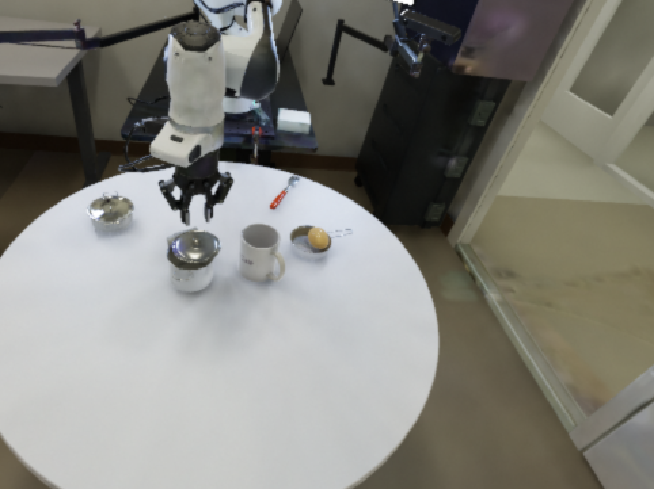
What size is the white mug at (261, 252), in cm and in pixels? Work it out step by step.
Physical size ~ 12.3 cm
Opposite edges: (261, 223), (261, 281)
Size in pixels = 281 - 223 = 58 px
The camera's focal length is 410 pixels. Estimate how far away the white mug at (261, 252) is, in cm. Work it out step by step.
Depth = focal length * physical size / size in pixels = 410 * 12.3 / 58 = 86.9 cm
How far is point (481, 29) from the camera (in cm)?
151.9
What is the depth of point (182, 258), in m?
0.803
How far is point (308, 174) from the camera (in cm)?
266.3
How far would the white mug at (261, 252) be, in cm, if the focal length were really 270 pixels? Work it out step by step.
Depth = focal length * physical size / size in pixels = 270 * 12.3 / 58 = 57.3 cm
